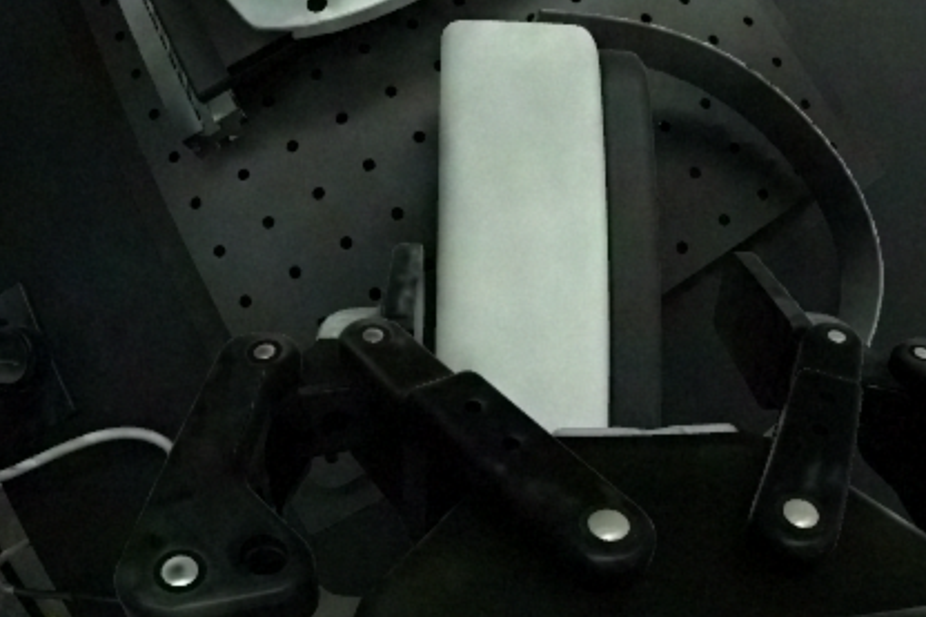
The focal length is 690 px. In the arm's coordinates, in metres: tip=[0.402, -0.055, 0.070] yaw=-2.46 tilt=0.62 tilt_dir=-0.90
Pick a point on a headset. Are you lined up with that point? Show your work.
Headset: pixel (515, 105)
Where the gripper would land if lowered straight down: (544, 283)
Error right in the picture ~ -0.010 m
Error up in the picture ~ 0.058 m
Picture right, in the arm's axes = (cos(yaw), sin(yaw)) = (cos(-2.46), sin(-2.46)) = (-0.777, -0.630)
Picture up, in the arm's axes = (-sin(yaw), cos(yaw)) = (0.630, -0.777)
Move = error right * picture right + error up * picture up = -0.010 * (-0.777, -0.630) + 0.058 * (0.630, -0.777) = (0.044, -0.039) m
Target = tip + move = (0.402, -0.055) + (0.044, -0.039) = (0.446, -0.094) m
Distance to move = sqrt(0.044**2 + (-0.039)**2) = 0.059 m
Lined up (within 0.02 m)? 0.059 >= 0.02, so no
